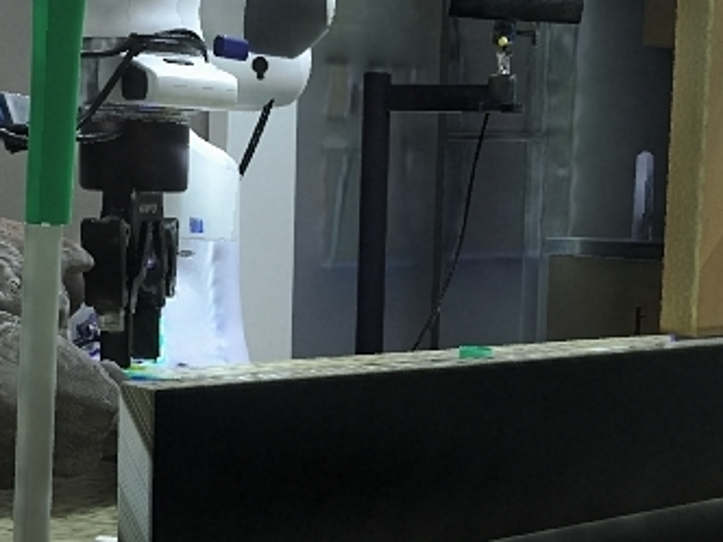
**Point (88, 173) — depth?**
103.9 centimeters

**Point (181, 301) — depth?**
157.5 centimeters

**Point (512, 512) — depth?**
64.9 centimeters

